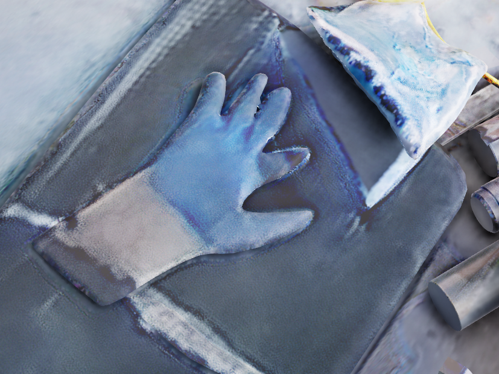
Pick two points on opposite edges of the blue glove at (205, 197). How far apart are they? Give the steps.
Physical span: about 23.1 cm
Edges: (95, 302), (281, 125)
Apparent span = sqrt((281 - 95)^2 + (302 - 125)^2) = 257 px
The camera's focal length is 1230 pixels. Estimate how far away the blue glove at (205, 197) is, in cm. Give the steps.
Distance from the camera = focal length * physical span / apparent span = 1230 * 23.1 / 257 = 110.6 cm
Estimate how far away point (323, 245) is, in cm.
109.9
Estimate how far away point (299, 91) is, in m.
1.139
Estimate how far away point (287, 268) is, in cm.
109.3
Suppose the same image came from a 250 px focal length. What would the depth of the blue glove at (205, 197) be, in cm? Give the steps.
Distance from the camera = focal length * physical span / apparent span = 250 * 23.1 / 257 = 22.5 cm
